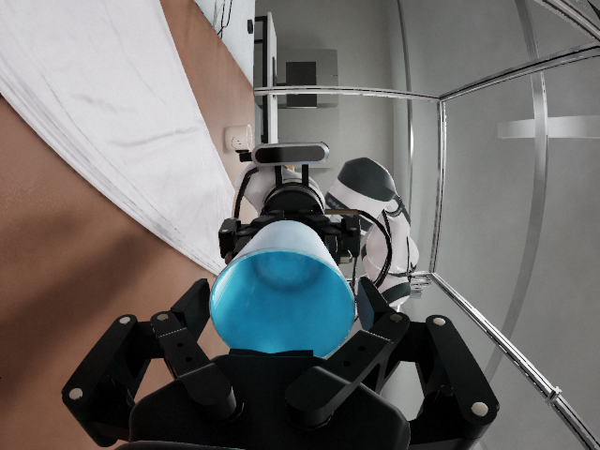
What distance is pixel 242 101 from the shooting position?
111.8 cm

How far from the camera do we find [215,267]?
2.386 ft

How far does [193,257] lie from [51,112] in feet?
1.503

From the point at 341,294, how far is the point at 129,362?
0.387 ft

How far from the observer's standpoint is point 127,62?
0.282m

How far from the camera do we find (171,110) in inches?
17.56

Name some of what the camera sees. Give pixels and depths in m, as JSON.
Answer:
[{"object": "white mug", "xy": [233, 139], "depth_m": 0.859}, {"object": "cup", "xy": [307, 298], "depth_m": 0.190}]

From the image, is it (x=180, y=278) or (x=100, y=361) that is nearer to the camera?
(x=100, y=361)

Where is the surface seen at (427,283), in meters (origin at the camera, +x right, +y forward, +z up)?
(0.861, 1.626, -0.394)

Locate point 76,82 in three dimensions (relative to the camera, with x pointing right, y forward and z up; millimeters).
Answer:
(-253, 195, 161)

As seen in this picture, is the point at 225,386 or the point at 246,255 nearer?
the point at 225,386

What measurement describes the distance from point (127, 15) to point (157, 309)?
494mm

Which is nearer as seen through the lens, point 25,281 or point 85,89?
point 25,281

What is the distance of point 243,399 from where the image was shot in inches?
2.59

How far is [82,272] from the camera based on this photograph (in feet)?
0.797

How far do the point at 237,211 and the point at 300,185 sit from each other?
3.57 inches

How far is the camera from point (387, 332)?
94 millimetres

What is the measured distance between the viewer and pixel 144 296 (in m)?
0.382
